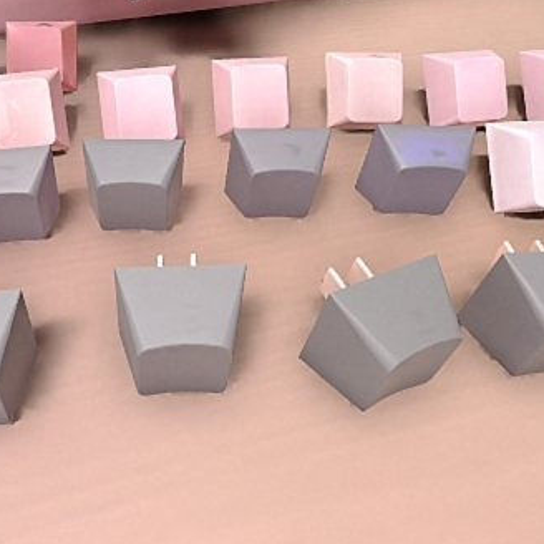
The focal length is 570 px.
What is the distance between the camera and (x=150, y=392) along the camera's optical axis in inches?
3.40

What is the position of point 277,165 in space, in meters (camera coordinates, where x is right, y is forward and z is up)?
(0.001, 0.104, 0.020)

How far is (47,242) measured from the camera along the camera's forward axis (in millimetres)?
103

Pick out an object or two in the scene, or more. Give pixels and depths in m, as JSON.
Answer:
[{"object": "keycap", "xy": [511, 319], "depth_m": 0.094}]

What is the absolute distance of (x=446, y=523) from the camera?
0.084 meters

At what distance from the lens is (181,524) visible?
78 millimetres

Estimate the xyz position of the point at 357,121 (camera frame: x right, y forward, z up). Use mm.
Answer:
(19, 134, 35)

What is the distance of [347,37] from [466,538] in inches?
5.42

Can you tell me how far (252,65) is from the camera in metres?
0.124

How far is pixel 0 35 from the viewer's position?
15.3 centimetres

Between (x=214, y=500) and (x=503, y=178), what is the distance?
8.3 cm

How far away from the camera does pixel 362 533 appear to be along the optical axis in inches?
3.20

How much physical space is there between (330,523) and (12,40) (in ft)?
0.386

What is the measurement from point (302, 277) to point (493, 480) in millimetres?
38

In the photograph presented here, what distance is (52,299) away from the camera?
0.095 m
